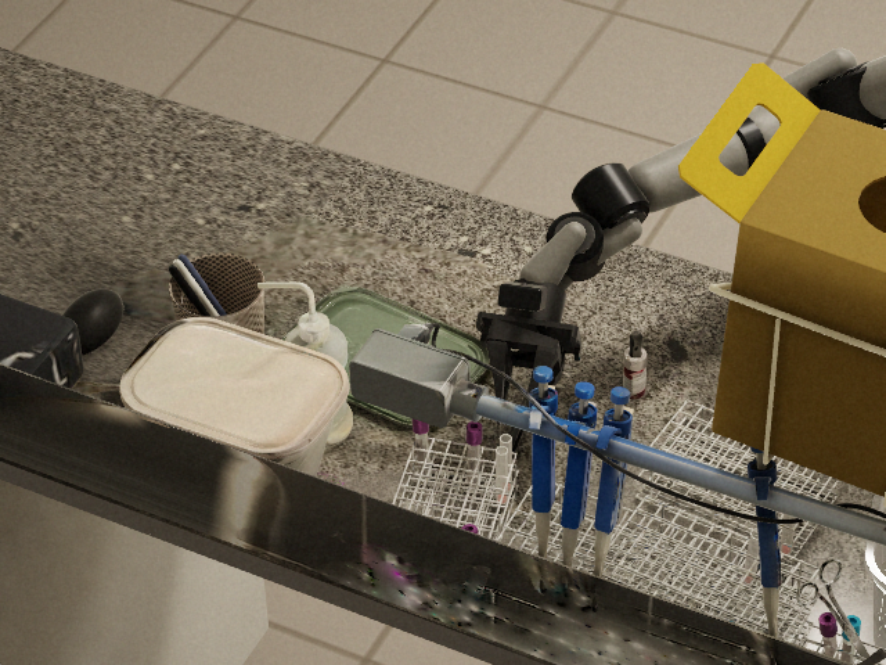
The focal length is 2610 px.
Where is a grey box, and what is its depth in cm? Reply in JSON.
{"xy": [389, 380], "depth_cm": 230.5}
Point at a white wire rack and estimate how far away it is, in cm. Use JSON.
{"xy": [625, 571], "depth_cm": 240.9}
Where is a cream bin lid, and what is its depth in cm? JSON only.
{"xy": [231, 395], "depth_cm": 253.0}
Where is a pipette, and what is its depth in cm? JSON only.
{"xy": [543, 474], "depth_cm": 232.8}
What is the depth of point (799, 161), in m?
2.090
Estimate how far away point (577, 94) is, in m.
4.494
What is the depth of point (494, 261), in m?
2.882
